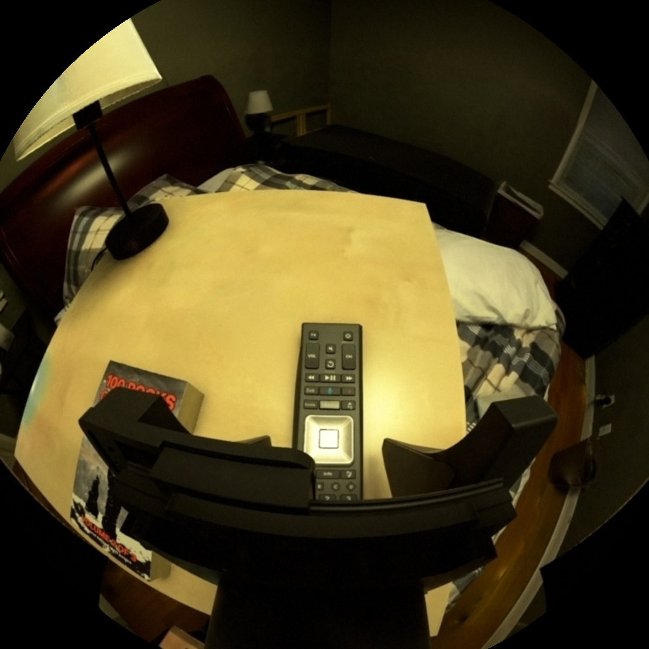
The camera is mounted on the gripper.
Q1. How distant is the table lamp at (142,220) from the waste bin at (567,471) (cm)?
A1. 202.9 cm

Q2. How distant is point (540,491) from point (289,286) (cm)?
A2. 185.2 cm

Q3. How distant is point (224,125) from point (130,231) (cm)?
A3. 145.4 cm

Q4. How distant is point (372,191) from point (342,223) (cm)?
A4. 149.5 cm

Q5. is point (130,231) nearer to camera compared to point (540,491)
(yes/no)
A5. Yes

